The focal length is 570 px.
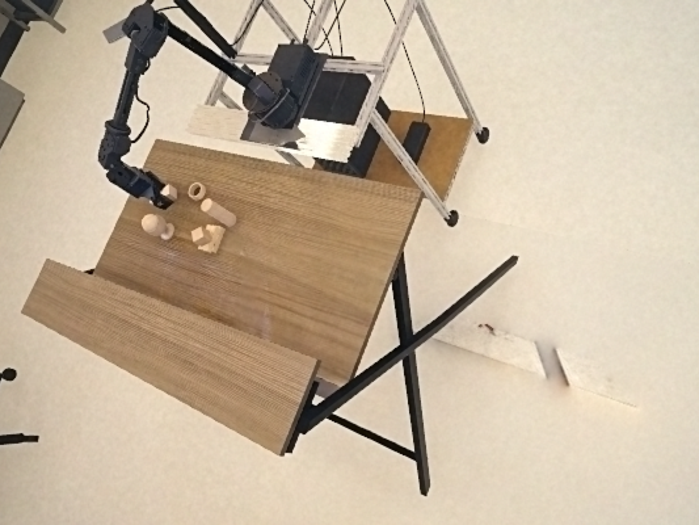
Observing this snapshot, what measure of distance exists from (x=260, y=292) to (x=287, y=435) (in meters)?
0.368

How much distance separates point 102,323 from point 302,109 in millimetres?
643

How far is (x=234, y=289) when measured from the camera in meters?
1.242

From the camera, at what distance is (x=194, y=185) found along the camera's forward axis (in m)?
1.383

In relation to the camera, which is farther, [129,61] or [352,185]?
[352,185]

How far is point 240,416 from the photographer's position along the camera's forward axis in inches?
38.32

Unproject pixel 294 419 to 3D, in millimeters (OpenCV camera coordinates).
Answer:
(-90, 255, 929)

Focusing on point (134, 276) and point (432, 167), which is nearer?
point (134, 276)

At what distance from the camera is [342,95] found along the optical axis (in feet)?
5.388

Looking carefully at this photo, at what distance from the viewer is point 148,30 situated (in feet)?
3.228

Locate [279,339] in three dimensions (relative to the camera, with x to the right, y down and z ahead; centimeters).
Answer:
(-14.0, 15.5, 115.0)

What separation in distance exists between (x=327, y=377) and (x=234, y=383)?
17.8 centimetres

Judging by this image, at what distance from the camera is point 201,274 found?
129.6 cm

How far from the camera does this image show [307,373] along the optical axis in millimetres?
945

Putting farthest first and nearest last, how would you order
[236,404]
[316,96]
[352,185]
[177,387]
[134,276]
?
[316,96], [134,276], [352,185], [177,387], [236,404]

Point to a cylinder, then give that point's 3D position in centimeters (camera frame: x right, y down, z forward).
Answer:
(207, 204), at (-30.7, -12.6, 123.1)

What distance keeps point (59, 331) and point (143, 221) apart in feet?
1.001

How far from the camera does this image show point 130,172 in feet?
3.847
